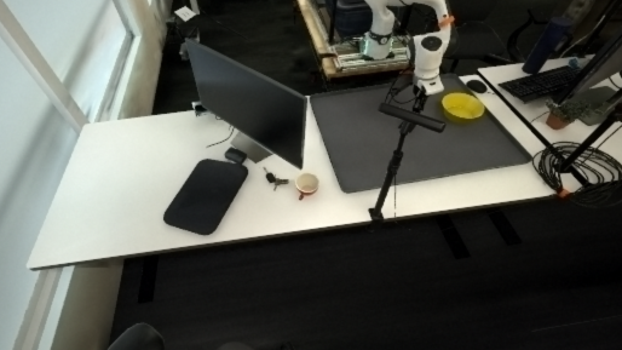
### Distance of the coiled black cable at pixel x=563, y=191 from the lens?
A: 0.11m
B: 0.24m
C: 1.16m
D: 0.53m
C

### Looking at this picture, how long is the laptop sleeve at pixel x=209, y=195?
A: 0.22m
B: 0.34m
B

